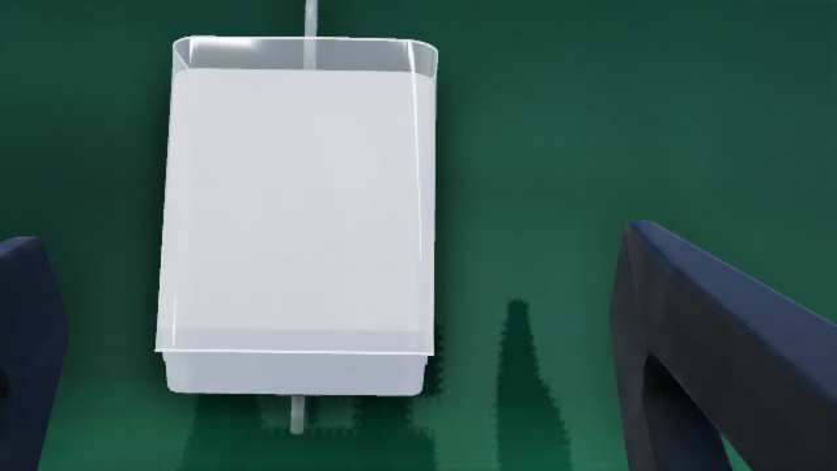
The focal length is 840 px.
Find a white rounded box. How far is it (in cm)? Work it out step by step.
Location: (287, 189)
Edges: (165, 208), (434, 224)
Size in the image = √((434 − 165)² + (224 − 208)²) = 269 px
Actual size ≈ 3.9 cm
Depth = focal length × actual size ÷ size in the image = 840 × 3.9 ÷ 269 = 12.2 cm
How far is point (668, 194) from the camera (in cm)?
14.4
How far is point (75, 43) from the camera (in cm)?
14.7
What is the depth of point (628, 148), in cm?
14.5
